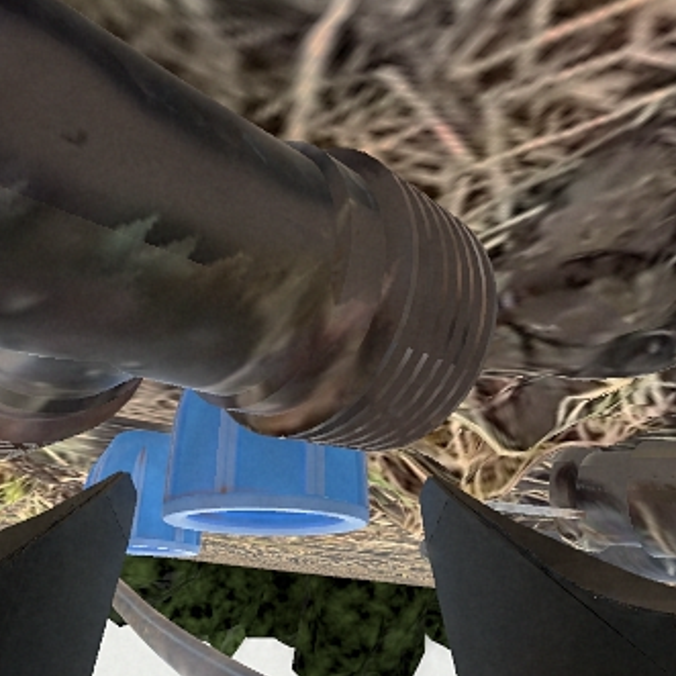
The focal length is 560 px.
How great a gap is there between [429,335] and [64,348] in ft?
0.145

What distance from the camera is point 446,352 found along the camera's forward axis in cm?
8.0

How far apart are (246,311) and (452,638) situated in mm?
100

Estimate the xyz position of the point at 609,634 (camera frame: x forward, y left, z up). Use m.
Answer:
(0.068, -0.033, -0.037)

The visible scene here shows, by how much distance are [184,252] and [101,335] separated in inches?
0.47

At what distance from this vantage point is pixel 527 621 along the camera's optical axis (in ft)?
0.289

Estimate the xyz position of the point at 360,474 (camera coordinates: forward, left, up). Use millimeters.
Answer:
(139, -5, -35)

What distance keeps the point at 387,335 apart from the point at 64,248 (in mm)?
38

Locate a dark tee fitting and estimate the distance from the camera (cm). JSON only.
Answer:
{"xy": [47, 190], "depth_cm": 4.4}

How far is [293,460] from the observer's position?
12.6 cm

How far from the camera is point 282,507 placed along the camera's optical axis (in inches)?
4.69

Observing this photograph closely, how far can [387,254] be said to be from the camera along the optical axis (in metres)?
0.072

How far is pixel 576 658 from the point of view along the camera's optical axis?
2.94 inches

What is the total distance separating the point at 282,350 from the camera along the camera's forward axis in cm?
6.7

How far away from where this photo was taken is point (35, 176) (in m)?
0.043
